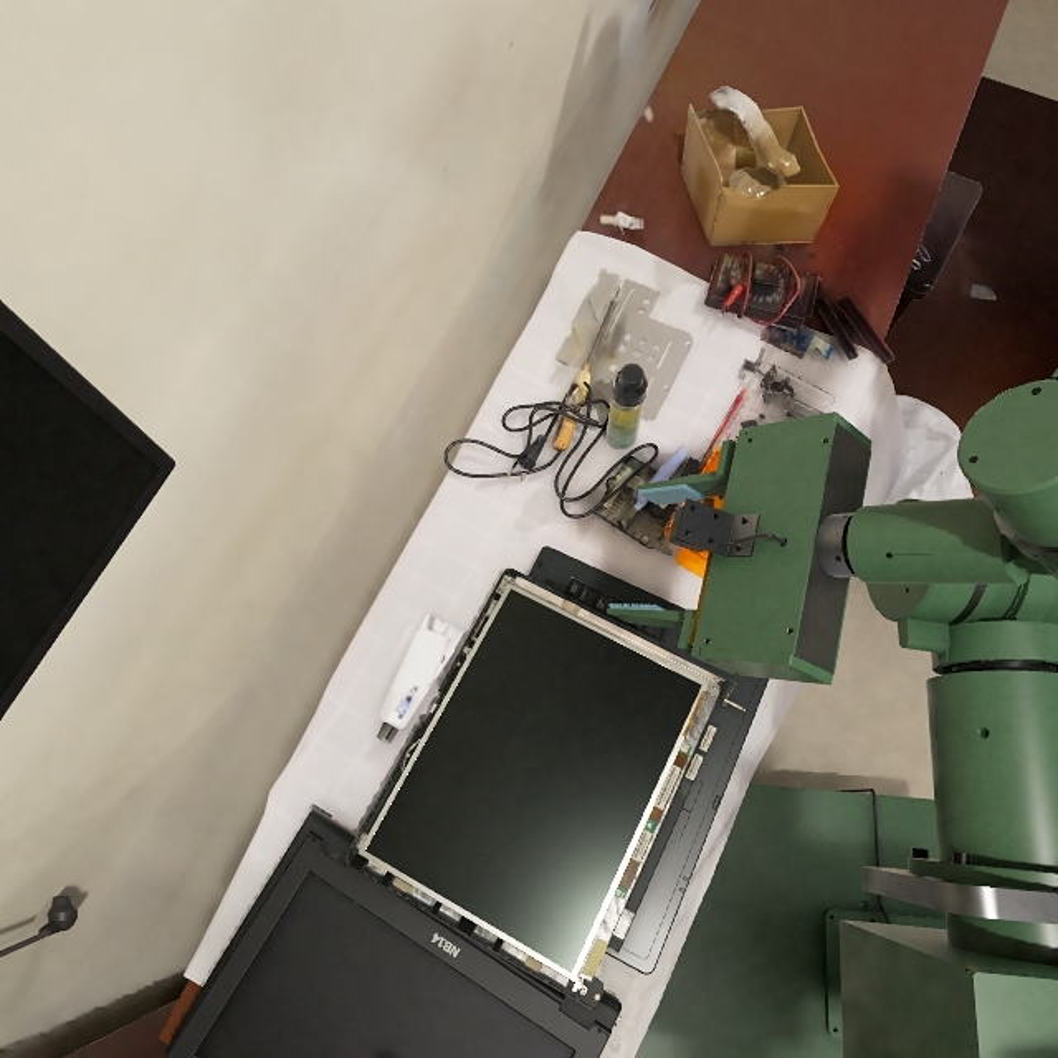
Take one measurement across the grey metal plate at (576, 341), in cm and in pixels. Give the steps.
Real span ~ 14.4 cm
Edge pixels: (574, 317), (679, 370)
Span in the image = sqrt((679 - 574)**2 + (370 - 317)**2) = 118 px
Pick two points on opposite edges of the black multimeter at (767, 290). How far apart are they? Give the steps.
Real span ~ 6.9 cm
Edge pixels: (760, 320), (774, 266)
Span in the image = sqrt((774 - 760)**2 + (320 - 266)**2) = 56 px
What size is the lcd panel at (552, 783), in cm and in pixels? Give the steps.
Real span ~ 32.9 cm
Edge pixels: (467, 937), (637, 631)
Span in the image = sqrt((637 - 467)**2 + (937 - 631)**2) = 350 px
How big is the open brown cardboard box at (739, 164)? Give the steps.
Real span ~ 18.2 cm
Edge pixels: (681, 167), (826, 162)
Span in the image = sqrt((826 - 681)**2 + (167 - 162)**2) = 145 px
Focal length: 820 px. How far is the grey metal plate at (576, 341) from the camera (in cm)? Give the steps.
Depth = focal length * real span / span in the image = 820 * 14.4 / 118 = 100.1 cm
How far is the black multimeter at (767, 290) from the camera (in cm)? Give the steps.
Depth = focal length * real span / span in the image = 820 * 6.9 / 56 = 101.0 cm
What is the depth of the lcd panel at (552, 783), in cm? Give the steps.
Depth = focal length * real span / span in the image = 820 * 32.9 / 350 = 77.1 cm
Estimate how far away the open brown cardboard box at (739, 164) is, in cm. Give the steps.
Depth = focal length * real span / span in the image = 820 * 18.2 / 145 = 102.9 cm
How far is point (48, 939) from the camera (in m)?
0.807
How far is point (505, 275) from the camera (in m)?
1.195
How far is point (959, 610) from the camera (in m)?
0.529
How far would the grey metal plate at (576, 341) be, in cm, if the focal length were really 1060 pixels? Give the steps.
Depth = focal length * real span / span in the image = 1060 * 14.4 / 118 = 129.4 cm
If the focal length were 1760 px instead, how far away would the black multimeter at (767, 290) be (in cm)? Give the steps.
Depth = focal length * real span / span in the image = 1760 * 6.9 / 56 = 216.9 cm
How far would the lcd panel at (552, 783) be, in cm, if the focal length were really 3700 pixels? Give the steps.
Depth = focal length * real span / span in the image = 3700 * 32.9 / 350 = 347.8 cm
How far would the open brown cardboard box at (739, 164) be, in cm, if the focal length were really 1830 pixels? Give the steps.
Depth = focal length * real span / span in the image = 1830 * 18.2 / 145 = 229.7 cm
